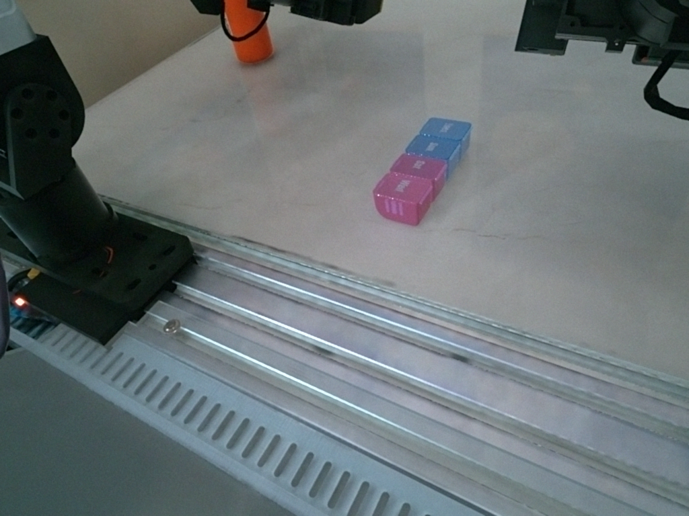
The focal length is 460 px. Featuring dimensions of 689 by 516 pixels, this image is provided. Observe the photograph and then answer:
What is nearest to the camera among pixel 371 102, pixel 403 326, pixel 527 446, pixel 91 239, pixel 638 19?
pixel 638 19

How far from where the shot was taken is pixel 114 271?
33.4cm

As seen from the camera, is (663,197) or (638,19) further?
(663,197)

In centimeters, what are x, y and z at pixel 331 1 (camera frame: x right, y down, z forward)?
(-1.3, -25.8, 45.8)

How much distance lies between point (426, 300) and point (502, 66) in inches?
13.34

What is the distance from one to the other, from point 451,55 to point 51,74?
1.400 feet

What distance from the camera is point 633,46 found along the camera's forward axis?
1.624ft

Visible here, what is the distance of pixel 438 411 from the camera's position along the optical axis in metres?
0.247

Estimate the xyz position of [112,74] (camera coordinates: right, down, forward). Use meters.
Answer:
(-0.350, -0.277, 0.688)

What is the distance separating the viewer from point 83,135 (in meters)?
0.552

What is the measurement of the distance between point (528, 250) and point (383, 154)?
0.169 meters

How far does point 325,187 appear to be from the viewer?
40.5cm

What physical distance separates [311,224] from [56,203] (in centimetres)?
18.2

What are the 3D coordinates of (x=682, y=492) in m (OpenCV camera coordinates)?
(0.157, 0.109, 0.212)

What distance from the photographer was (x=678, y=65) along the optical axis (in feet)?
0.682

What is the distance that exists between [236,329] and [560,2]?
262 millimetres

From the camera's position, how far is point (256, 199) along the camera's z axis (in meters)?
0.409

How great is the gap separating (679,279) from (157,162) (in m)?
0.464

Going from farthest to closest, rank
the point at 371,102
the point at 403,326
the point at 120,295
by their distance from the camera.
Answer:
the point at 371,102 > the point at 120,295 > the point at 403,326

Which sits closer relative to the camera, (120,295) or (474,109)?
(120,295)

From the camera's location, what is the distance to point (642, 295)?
27.9 cm

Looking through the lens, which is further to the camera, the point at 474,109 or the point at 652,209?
the point at 474,109

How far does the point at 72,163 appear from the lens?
309 mm
